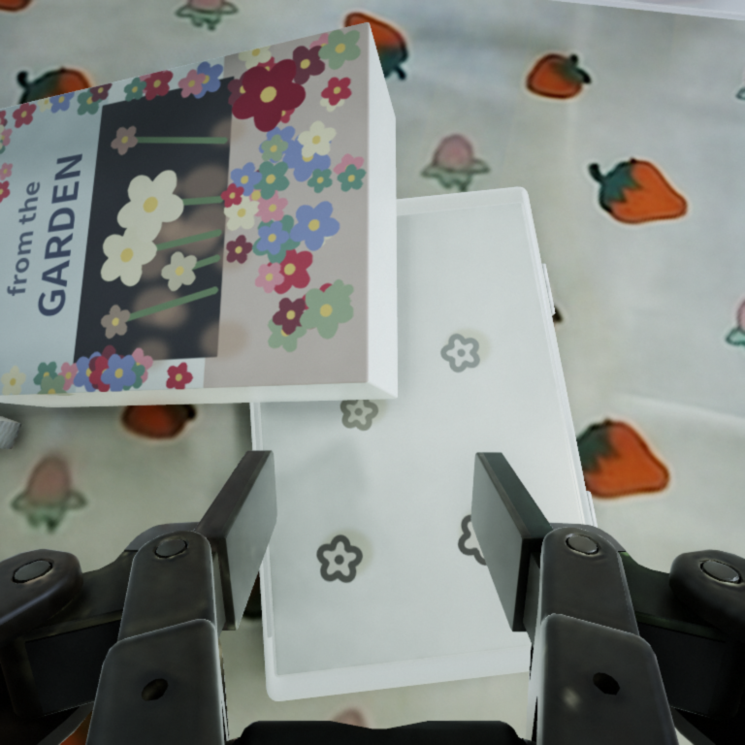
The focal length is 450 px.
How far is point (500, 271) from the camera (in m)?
0.195
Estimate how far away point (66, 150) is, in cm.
17.2
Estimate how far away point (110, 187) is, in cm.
16.3
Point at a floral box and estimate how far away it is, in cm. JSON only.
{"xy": [187, 242], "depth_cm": 15.1}
